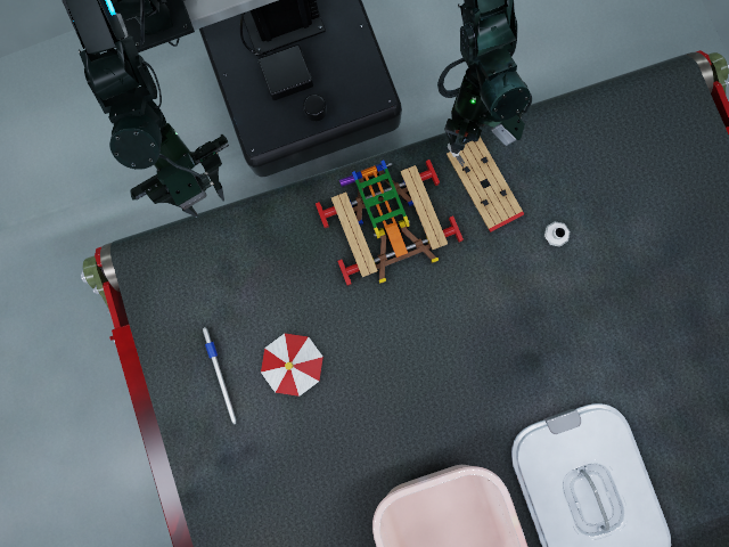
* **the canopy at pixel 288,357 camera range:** 1.05m
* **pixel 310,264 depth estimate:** 1.09m
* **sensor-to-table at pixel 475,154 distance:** 1.11m
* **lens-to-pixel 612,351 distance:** 1.07m
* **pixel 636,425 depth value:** 1.06m
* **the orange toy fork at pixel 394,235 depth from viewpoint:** 1.07m
